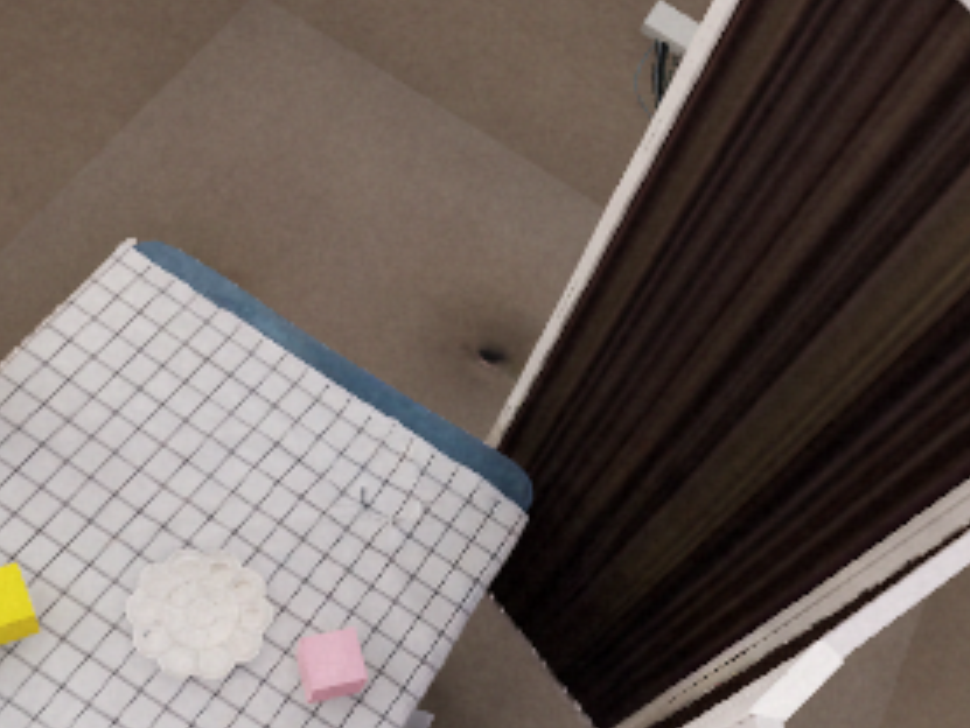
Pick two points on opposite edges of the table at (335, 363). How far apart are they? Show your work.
True size ≈ 66.2 cm
Edges: (150, 241), (532, 494)
Apparent size = √((532 - 150)² + (494 - 241)²) = 458 px
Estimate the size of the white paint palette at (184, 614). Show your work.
True size ≈ 18.0 cm
Edges: (126, 614), (273, 614)
Apparent size = 273 - 126 = 147 px
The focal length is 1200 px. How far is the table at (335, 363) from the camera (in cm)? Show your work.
Depth = focal length · true size / apparent size = 1200 · 66.2 / 458 = 173.4 cm
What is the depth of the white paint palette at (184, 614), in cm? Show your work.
Depth = focal length · true size / apparent size = 1200 · 18.0 / 147 = 146.9 cm
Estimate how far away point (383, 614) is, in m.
1.627
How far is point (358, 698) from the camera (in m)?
1.571
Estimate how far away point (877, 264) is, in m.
1.123
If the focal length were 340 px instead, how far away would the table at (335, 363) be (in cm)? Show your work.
Depth = focal length · true size / apparent size = 340 · 66.2 / 458 = 49.1 cm
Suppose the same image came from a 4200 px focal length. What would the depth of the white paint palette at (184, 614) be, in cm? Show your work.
Depth = focal length · true size / apparent size = 4200 · 18.0 / 147 = 514.3 cm
